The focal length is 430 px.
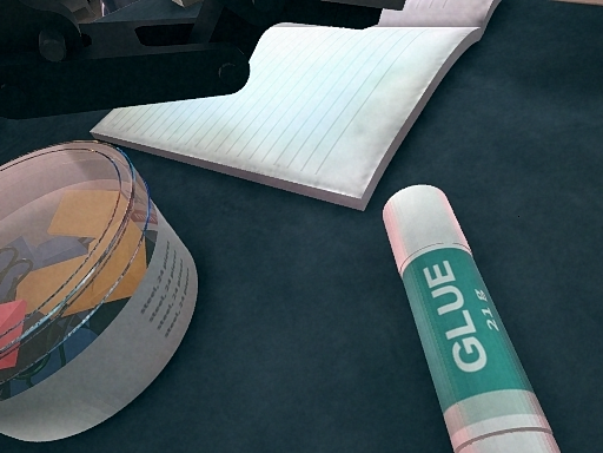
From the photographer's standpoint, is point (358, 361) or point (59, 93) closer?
point (59, 93)

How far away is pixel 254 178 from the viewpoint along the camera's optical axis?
0.707 ft

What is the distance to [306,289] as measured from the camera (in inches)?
6.59

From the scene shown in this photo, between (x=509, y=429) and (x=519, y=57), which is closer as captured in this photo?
(x=509, y=429)

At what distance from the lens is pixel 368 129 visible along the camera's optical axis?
205 millimetres

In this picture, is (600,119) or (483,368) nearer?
(483,368)

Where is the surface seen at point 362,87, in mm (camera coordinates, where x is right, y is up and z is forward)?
(32, 72, 225)

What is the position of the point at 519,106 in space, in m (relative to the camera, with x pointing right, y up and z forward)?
(0.102, 0.056, 0.202)

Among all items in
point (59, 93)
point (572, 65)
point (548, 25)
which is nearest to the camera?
point (59, 93)

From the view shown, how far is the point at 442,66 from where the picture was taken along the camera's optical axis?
0.711ft

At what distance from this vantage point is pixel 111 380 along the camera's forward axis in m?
0.141

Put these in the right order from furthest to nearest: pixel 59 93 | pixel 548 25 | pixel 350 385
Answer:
pixel 548 25 > pixel 350 385 > pixel 59 93

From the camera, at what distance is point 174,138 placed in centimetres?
25.3

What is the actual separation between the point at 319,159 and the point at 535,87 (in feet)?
0.359

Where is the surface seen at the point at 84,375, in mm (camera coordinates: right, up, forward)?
(-66, -46, 132)

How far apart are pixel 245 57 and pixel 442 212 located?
0.080m

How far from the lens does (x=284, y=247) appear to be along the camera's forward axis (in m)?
0.185

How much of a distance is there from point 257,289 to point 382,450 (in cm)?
7.5

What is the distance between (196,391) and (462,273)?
98mm

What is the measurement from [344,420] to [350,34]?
0.223 meters

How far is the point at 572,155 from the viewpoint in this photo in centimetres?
17.5

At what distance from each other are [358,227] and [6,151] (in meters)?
0.289

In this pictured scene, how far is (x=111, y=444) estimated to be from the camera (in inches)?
5.82
